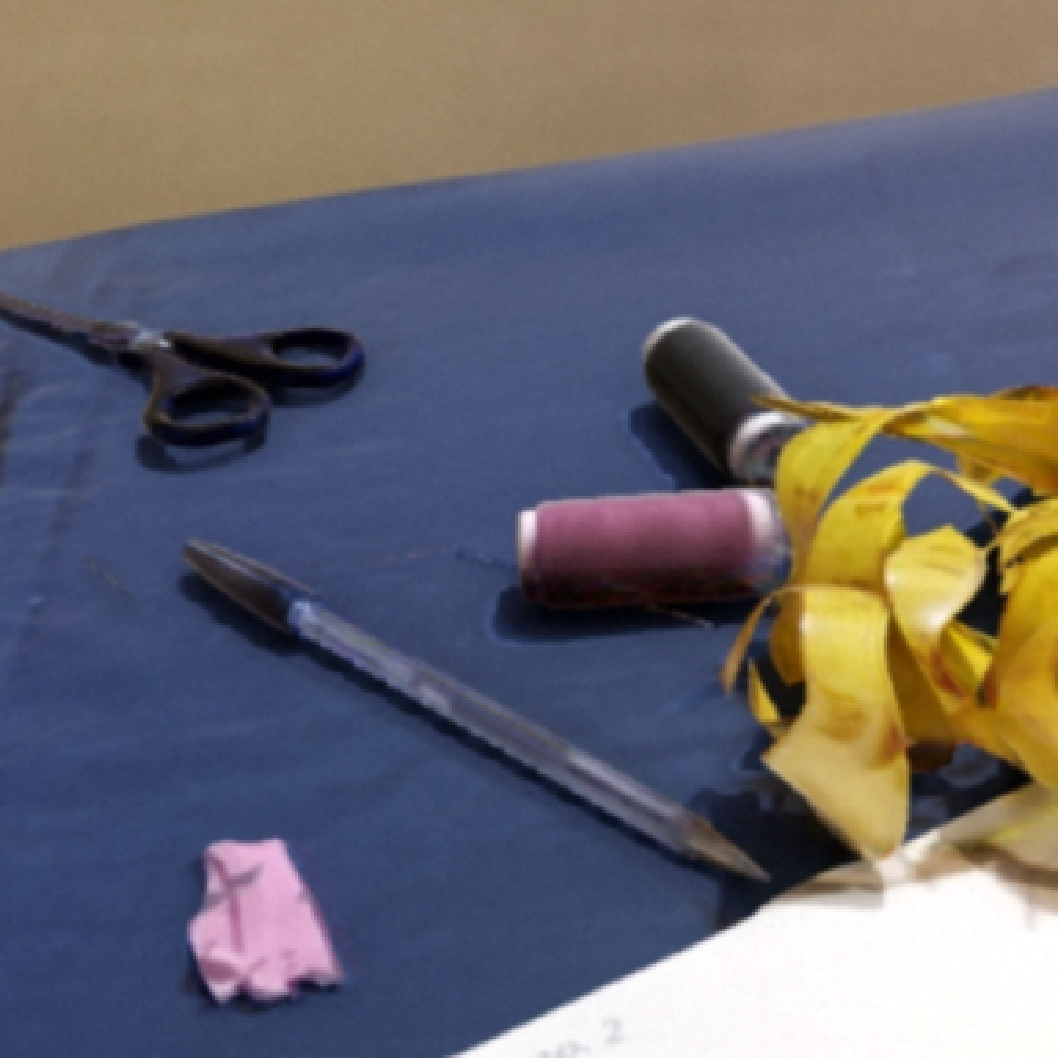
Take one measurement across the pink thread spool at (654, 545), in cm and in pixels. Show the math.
Real size ~ 2.2 cm
Opposite edges: (651, 496), (658, 603)
Size in the image = sqrt((658 - 651)**2 + (603 - 496)**2) = 107 px
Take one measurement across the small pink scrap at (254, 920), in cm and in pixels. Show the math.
Real size ~ 2.3 cm
Opposite edges: (193, 942), (316, 900)
Size in the image = sqrt((316 - 193)**2 + (942 - 900)**2) = 130 px
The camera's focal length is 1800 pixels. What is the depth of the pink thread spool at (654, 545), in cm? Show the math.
Depth = focal length * real size / size in the image = 1800 * 2.2 / 107 = 37.0 cm
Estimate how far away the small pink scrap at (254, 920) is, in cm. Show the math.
Depth = focal length * real size / size in the image = 1800 * 2.3 / 130 = 31.8 cm
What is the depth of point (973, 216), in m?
0.495
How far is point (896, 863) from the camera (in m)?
0.306
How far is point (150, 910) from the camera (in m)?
0.335
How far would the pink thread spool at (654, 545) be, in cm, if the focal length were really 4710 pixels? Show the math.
Depth = focal length * real size / size in the image = 4710 * 2.2 / 107 = 96.8 cm
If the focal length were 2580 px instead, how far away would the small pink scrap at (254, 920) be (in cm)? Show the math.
Depth = focal length * real size / size in the image = 2580 * 2.3 / 130 = 45.6 cm
